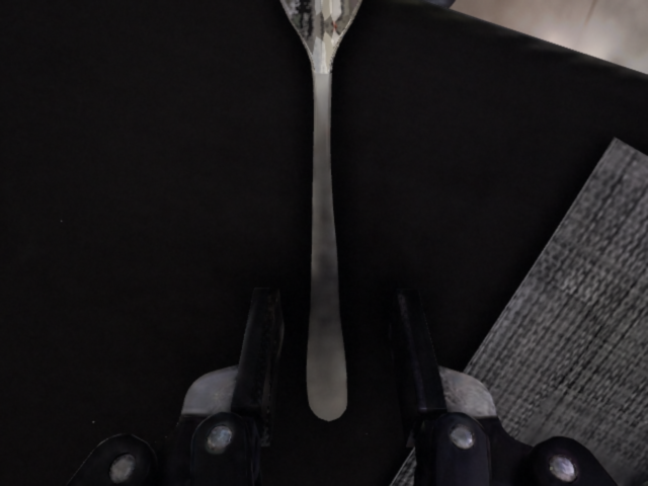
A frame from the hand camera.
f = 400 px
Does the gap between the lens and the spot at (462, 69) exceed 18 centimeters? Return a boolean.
false
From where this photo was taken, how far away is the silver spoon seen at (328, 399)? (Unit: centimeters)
Maybe 13.4 centimeters.
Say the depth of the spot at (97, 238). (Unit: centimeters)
Roughly 12.8 centimeters from the viewpoint.
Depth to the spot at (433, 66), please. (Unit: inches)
Roughly 4.6 inches.
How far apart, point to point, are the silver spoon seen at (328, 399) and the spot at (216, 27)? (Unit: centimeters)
~11.9 centimeters
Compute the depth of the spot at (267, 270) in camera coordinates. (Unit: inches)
5.1 inches or so.
